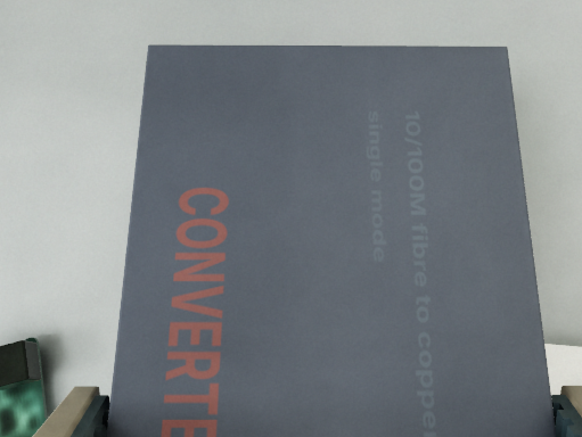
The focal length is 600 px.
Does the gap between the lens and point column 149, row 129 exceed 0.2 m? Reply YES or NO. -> NO
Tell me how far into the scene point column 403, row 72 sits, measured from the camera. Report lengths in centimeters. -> Roughly 11.8 cm.
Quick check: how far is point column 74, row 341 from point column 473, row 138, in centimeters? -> Approximately 13.2 cm.
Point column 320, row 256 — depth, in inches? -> 4.2 in.
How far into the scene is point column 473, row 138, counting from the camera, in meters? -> Approximately 0.113 m.
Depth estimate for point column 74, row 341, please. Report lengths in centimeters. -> Close to 18.3 cm.
